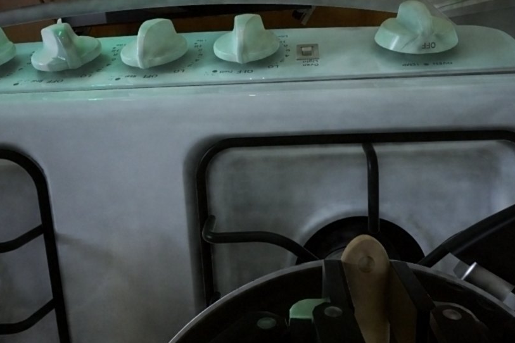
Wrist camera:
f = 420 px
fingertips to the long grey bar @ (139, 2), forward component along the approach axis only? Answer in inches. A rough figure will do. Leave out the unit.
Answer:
11
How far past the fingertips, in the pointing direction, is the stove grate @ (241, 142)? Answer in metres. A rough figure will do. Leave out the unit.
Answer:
0.12
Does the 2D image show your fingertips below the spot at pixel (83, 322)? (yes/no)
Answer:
no
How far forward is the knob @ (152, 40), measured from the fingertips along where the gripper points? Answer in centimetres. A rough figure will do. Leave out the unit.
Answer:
16
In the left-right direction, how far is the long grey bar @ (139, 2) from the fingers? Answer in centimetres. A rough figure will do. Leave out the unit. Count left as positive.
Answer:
18
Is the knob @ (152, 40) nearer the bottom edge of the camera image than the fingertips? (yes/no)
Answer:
no
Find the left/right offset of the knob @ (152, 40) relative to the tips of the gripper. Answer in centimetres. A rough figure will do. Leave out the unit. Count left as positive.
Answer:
13
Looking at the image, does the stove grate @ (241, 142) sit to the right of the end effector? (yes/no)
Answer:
no
